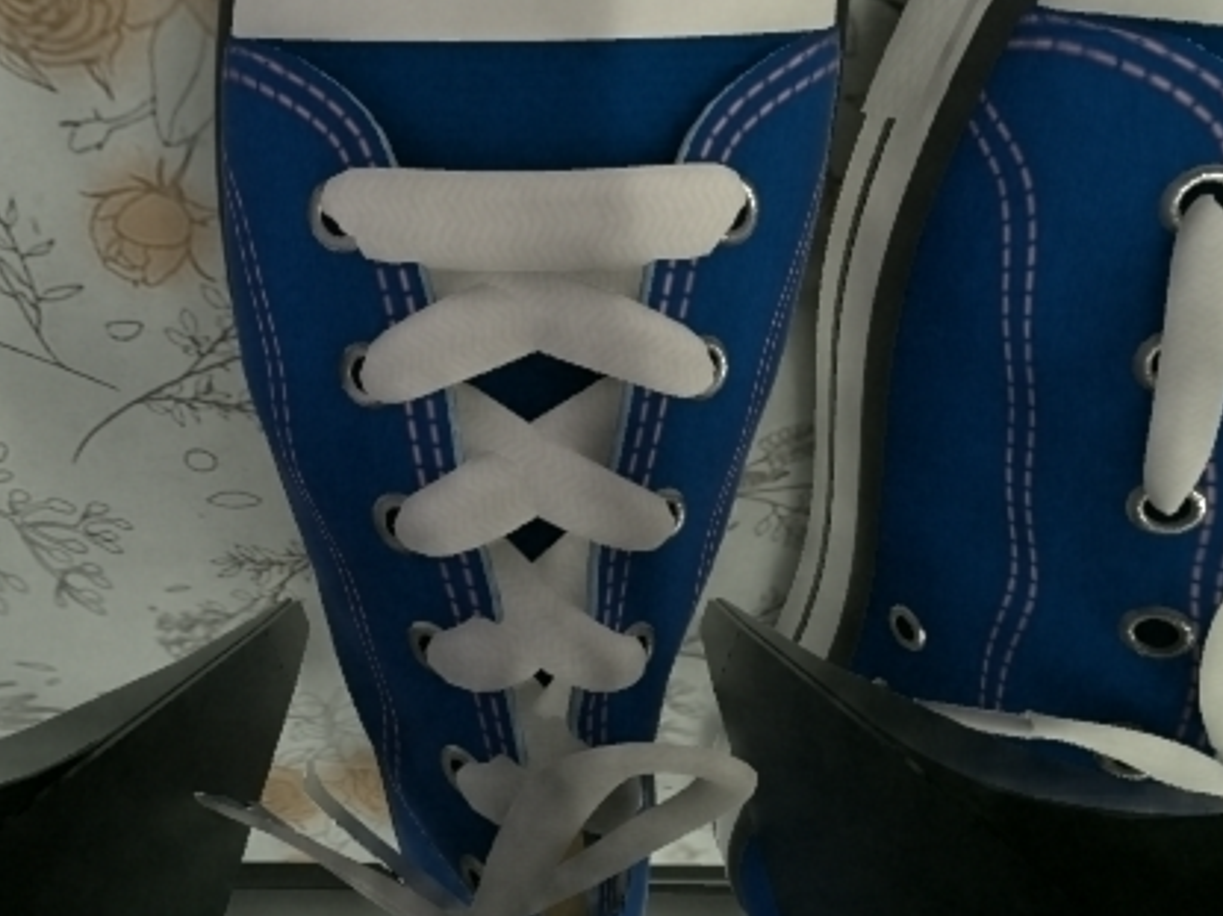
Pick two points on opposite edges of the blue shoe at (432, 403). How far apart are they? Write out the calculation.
True size ≈ 6.8 cm
Endpoints: (250, 399), (762, 411)
Apparent size = √((762 − 250)² + (411 − 399)²) = 512 px
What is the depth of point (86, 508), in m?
0.149
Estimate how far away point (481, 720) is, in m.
0.087
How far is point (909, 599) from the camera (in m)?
0.116
